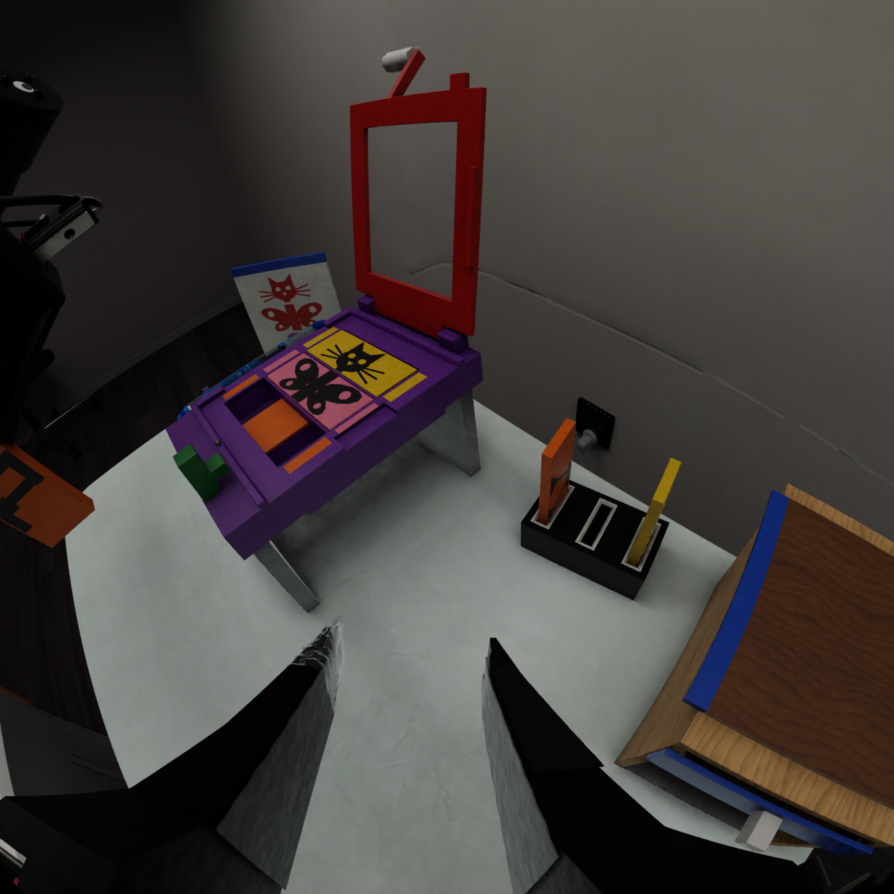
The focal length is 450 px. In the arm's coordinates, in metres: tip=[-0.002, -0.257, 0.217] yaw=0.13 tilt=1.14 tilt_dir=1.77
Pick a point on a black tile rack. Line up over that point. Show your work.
Black tile rack: at (589, 518)
Spot straight below the gripper: (470, 736)
Gap right in the picture ~ 0.084 m
Gap up in the picture ~ 0.135 m
Picture right, in the arm's axes = (cos(yaw), sin(yaw)) = (cos(0.13), sin(0.13)) = (0.992, 0.130)
Picture up, in the arm's axes = (-sin(yaw), cos(yaw)) = (-0.130, 0.992)
Move = gap right * picture right + gap up * picture up = 0.084 * (0.992, 0.130) + 0.135 * (-0.130, 0.992) = (0.066, 0.145) m
Goal = tip + move = (-0.002, -0.257) + (0.066, 0.145) = (0.064, -0.112) m
Distance to move = sqrt(0.066**2 + 0.145**2) = 0.159 m
Lined up already (within 0.02 m)? 0.159 >= 0.02, so no
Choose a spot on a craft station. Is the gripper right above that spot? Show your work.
Craft station: at (235, 435)
Spot straight below the gripper: (470, 736)
Gap right in the picture ~ -0.139 m
Gap up in the picture ~ 0.152 m
Picture right, in the arm's axes = (cos(yaw), sin(yaw)) = (cos(0.13), sin(0.13)) = (0.992, 0.130)
Picture up, in the arm's axes = (-sin(yaw), cos(yaw)) = (-0.130, 0.992)
Move = gap right * picture right + gap up * picture up = -0.139 * (0.992, 0.130) + 0.152 * (-0.130, 0.992) = (-0.158, 0.133) m
Goal = tip + move = (-0.002, -0.257) + (-0.158, 0.133) = (-0.160, -0.124) m
Distance to move = sqrt((-0.158)**2 + 0.133**2) = 0.207 m
Lined up (within 0.02 m)? 0.207 >= 0.02, so no
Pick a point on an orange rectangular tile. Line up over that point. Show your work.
Orange rectangular tile: at (24, 489)
Spot straight below the gripper: (470, 736)
Gap right in the picture ~ -0.162 m
Gap up in the picture ~ 0.036 m
Picture right, in the arm's axes = (cos(yaw), sin(yaw)) = (cos(0.13), sin(0.13)) = (0.992, 0.130)
Picture up, in the arm's axes = (-sin(yaw), cos(yaw)) = (-0.130, 0.992)
Move = gap right * picture right + gap up * picture up = -0.162 * (0.992, 0.130) + 0.036 * (-0.130, 0.992) = (-0.165, 0.015) m
Goal = tip + move = (-0.002, -0.257) + (-0.165, 0.015) = (-0.167, -0.242) m
Distance to move = sqrt((-0.165)**2 + 0.015**2) = 0.166 m
Lined up already (within 0.02 m)? 0.166 >= 0.02, so no
